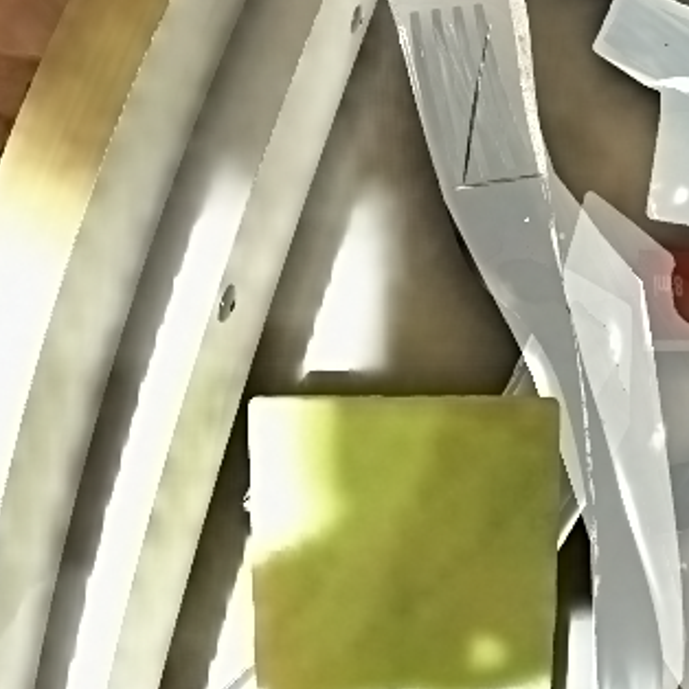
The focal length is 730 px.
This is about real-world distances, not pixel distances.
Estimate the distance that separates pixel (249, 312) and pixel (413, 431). 4.7 cm
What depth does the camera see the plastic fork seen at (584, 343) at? 15.4 cm
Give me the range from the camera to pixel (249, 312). 16.6 cm
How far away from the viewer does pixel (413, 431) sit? 15.4 cm
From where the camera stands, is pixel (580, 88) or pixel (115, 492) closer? Pixel (115, 492)
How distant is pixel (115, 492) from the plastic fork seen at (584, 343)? 10.4 cm
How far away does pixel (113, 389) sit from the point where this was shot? 13.6 cm
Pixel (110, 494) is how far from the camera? 13.4 cm
